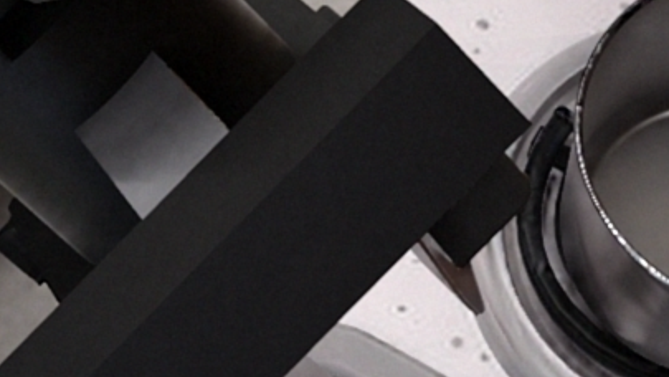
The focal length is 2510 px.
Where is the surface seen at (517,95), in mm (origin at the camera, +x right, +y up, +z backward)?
(51, 26, -697)

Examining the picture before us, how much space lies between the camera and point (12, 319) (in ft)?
4.045

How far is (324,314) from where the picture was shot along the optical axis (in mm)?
397

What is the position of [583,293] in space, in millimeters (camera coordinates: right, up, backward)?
(65, -27, -653)

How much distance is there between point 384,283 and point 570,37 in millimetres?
92

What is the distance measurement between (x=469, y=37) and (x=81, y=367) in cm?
34.0

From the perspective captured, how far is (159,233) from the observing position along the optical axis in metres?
0.401

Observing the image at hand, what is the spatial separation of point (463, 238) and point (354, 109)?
77mm

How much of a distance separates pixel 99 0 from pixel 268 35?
44 mm

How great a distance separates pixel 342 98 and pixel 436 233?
7.1cm

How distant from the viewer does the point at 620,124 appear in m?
0.680

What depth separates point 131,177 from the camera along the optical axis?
0.421 m

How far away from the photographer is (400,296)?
684 millimetres

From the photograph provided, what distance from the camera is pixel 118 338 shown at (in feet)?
1.272

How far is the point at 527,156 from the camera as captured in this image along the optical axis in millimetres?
694

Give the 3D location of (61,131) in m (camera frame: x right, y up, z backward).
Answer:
(-0.049, 0.010, -0.448)

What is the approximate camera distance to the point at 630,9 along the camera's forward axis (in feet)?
2.041

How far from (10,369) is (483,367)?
0.288 m
